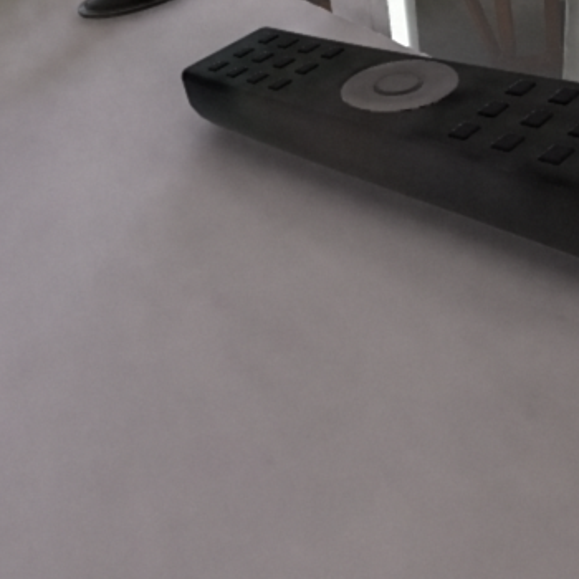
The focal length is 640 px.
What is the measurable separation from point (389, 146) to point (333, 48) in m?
0.07

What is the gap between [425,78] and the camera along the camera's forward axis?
0.622 ft

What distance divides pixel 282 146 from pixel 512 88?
0.07 m

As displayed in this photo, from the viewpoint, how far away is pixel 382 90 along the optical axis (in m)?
0.19

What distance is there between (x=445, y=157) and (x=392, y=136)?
0.69 inches

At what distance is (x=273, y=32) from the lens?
0.812 feet

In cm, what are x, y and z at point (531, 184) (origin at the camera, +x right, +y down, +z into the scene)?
(5.5, -2.5, 14.8)

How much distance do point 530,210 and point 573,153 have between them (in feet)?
0.05

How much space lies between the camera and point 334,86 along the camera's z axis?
0.20 meters

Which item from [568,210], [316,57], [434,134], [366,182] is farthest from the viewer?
[316,57]

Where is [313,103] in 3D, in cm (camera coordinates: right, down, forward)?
(0.7, -6.0, 19.4)

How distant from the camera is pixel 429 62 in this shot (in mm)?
196

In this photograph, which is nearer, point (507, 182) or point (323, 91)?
point (507, 182)

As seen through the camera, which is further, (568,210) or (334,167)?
(334,167)

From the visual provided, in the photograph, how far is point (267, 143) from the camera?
221 mm

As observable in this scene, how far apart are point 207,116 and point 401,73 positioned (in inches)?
3.21

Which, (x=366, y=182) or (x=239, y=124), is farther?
(x=239, y=124)

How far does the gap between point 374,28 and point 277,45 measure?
10.1 centimetres

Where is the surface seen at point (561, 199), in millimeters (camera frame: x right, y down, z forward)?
(60, -22, 144)

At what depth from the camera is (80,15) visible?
1.411 ft

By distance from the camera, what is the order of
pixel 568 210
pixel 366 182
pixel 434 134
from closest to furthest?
pixel 568 210 → pixel 434 134 → pixel 366 182

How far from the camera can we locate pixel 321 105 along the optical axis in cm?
19.2

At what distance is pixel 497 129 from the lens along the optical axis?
0.16m
